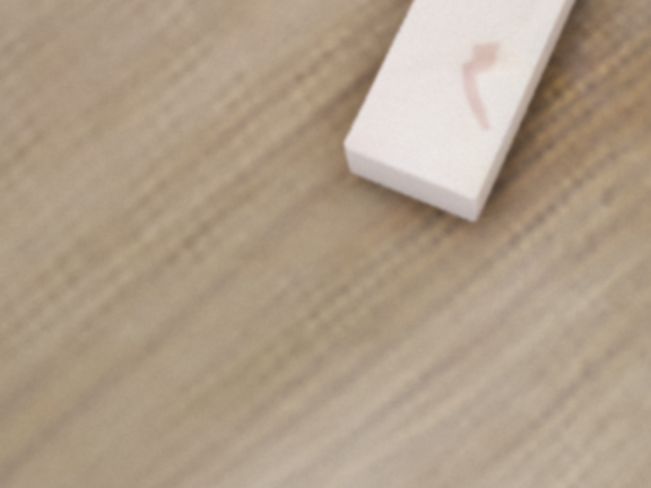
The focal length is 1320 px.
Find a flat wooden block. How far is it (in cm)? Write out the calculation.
Position in the image: (431, 142)
Endpoints: (400, 29), (535, 89)
Size in the image = √((535 − 400)² + (89 − 29)²) = 148 px
True size ≈ 3.0 cm
Distance from the camera = focal length × true size ÷ size in the image = 1320 × 3.0 ÷ 148 = 26.8 cm
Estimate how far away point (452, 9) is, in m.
0.270
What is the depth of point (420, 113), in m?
0.262
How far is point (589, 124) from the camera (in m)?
0.278
